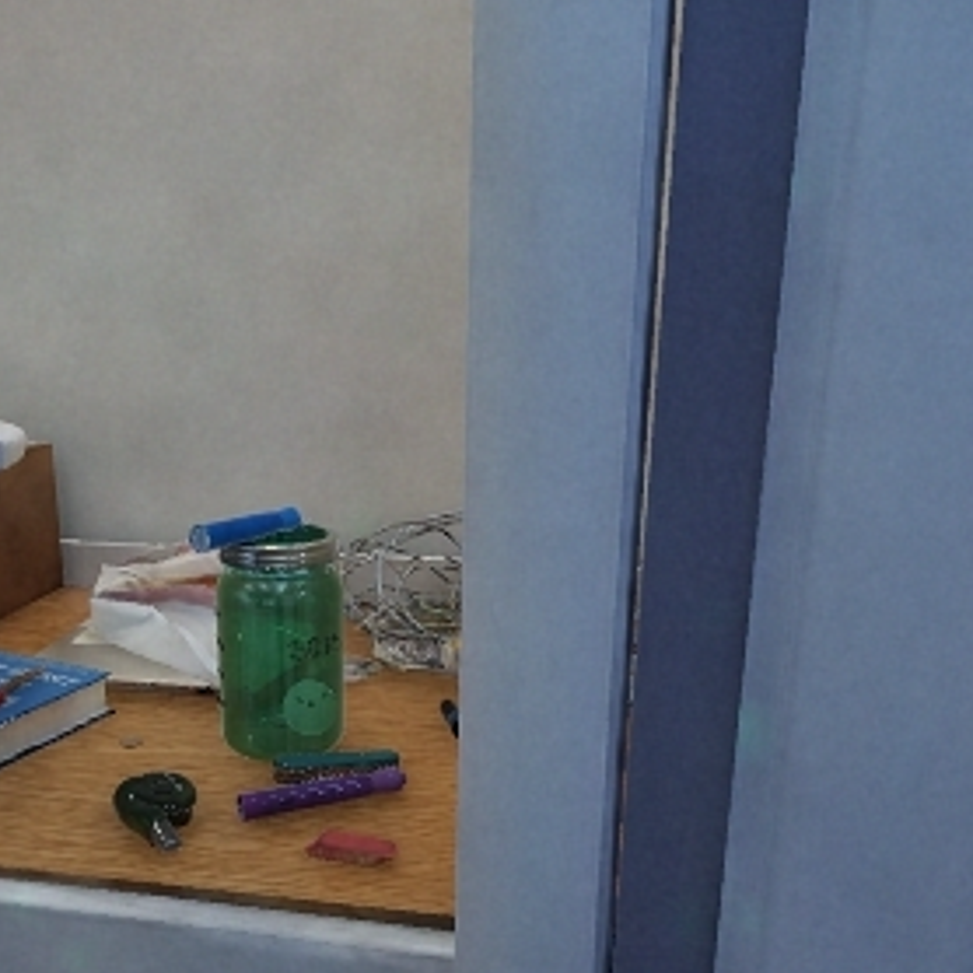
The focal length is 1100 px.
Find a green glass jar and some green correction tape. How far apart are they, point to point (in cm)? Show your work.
Green glass jar: pixel (264, 698), depth ≈ 78.9 cm
Green correction tape: pixel (173, 796), depth ≈ 72.1 cm
Offset in the image plane ≈ 7.9 cm
Depth offset = 78.9 - 72.1 = 6.8 cm
Straight-line distance = sqrt(offset in the image plane^2 + depth offset^2) = sqrt(7.9^2 + 6.8^2) = 10.4 cm
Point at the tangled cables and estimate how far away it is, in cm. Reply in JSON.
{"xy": [404, 621], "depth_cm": 104.5}
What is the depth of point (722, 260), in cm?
38.5
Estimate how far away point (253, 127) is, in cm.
111.4
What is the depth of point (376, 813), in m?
0.74
